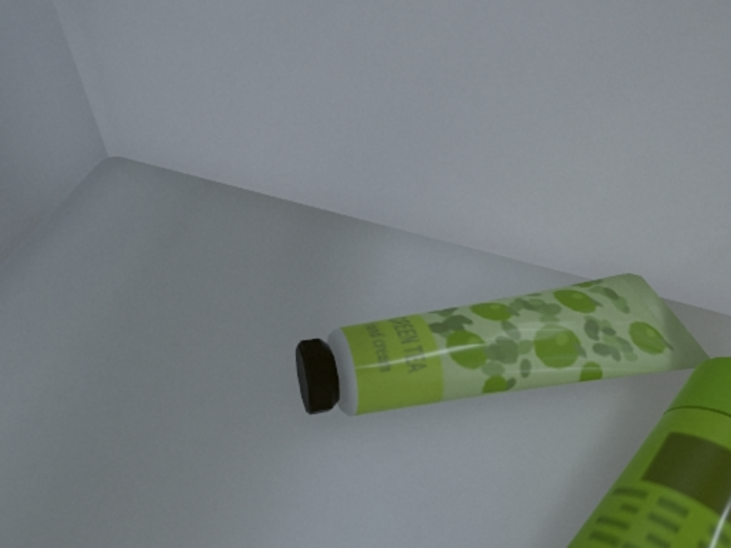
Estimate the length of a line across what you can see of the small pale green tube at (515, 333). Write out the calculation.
Real size ≈ 2.8 cm
Endpoints: (510, 296), (523, 389)
Size in pixels = √((523 - 510)² + (389 - 296)²) = 94 px
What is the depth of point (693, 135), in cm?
14.9
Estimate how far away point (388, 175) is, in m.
0.189
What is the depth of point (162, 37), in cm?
18.7
